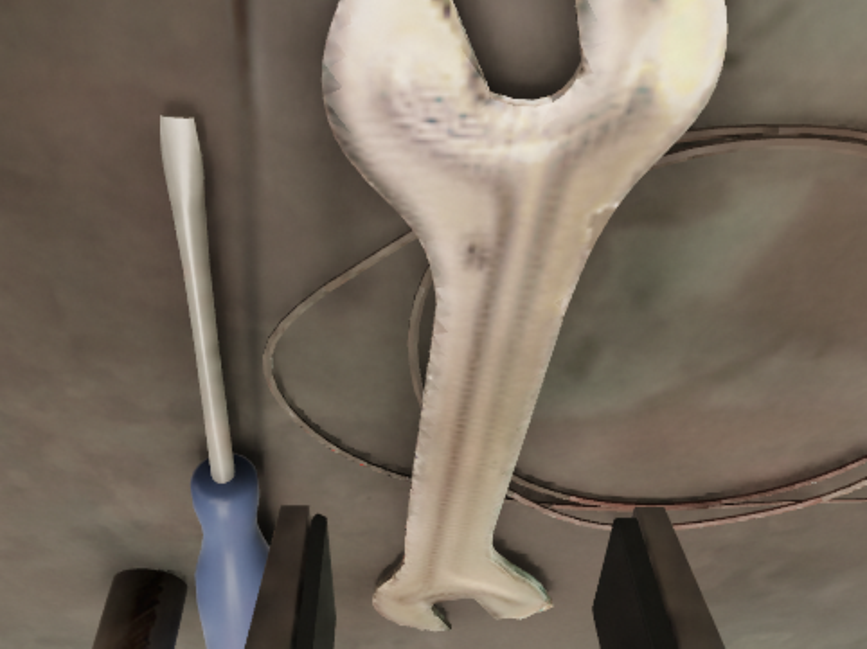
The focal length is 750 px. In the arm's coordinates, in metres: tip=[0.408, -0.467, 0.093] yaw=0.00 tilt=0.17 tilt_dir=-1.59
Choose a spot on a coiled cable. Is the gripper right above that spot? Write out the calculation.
Coiled cable: at (855, 486)
Spot straight below the gripper: (458, 385)
Gap right in the picture ≈ 0.084 m
Gap up in the picture ≈ -0.033 m
Picture right, in the arm's axes = (cos(yaw), sin(yaw)) = (cos(0.00), sin(0.00)) = (1.000, 0.000)
Picture up, in the arm's axes = (-sin(yaw), cos(yaw)) = (0.000, 1.000)
Move = gap right · picture right + gap up · picture up = 0.084 · (1.000, 0.000) + (-0.033) · (0.000, 1.000) = (0.084, -0.033) m
New position = tip + move = (0.408, -0.467) + (0.084, -0.033) = (0.492, -0.500) m
Length of the move = √(0.084² + (-0.033)²) = 0.090 m
Lined up (within 0.02 m)? 0.090 ≥ 0.02, so no
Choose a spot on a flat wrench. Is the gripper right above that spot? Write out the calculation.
Flat wrench: at (425, 133)
Spot straight below the gripper: (458, 385)
Gap right in the picture ≈ -0.007 m
Gap up in the picture ≈ 0.052 m
Picture right, in the arm's axes = (cos(yaw), sin(yaw)) = (cos(0.00), sin(0.00)) = (1.000, 0.000)
Picture up, in the arm's axes = (-sin(yaw), cos(yaw)) = (0.000, 1.000)
Move = gap right · picture right + gap up · picture up = -0.007 · (1.000, 0.000) + 0.052 · (0.000, 1.000) = (-0.007, 0.052) m
New position = tip + move = (0.408, -0.467) + (-0.007, 0.052) = (0.401, -0.415) m
Length of the move = √((-0.007)² + 0.052²) = 0.052 m
Lined up (within 0.02 m)? 0.052 ≥ 0.02, so no
